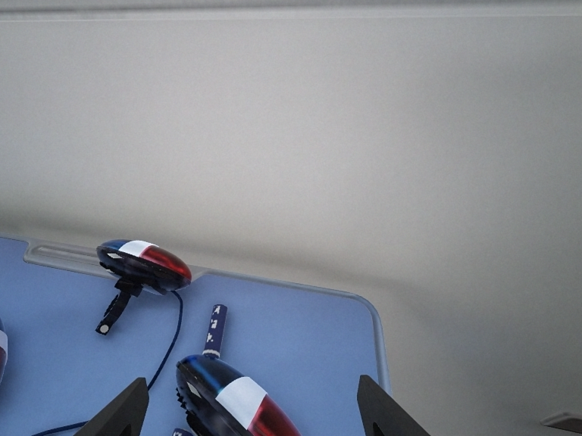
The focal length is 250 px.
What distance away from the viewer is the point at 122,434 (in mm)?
85

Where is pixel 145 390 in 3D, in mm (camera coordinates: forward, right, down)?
(98, -62, 74)

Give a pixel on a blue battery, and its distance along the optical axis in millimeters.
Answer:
[216, 332], 208 millimeters

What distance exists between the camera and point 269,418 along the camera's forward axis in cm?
14.0

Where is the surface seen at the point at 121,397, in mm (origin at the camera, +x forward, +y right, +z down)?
(83, -62, 66)

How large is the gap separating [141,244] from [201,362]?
130mm

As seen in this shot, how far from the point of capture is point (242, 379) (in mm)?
156

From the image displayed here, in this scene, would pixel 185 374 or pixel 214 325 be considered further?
pixel 214 325

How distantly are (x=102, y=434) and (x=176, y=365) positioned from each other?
0.102 metres

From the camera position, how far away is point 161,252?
22.6 cm

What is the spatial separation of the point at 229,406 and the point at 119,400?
0.075 meters

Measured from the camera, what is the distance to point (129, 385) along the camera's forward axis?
9.0 centimetres

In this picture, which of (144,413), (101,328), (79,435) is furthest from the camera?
(101,328)

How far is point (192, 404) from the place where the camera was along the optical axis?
144 mm

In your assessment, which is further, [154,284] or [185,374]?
[154,284]

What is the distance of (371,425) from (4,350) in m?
0.273

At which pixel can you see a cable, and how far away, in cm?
(164,361), 19.6 cm

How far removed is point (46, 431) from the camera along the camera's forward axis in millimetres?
153

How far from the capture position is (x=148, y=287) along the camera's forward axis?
21.4 cm
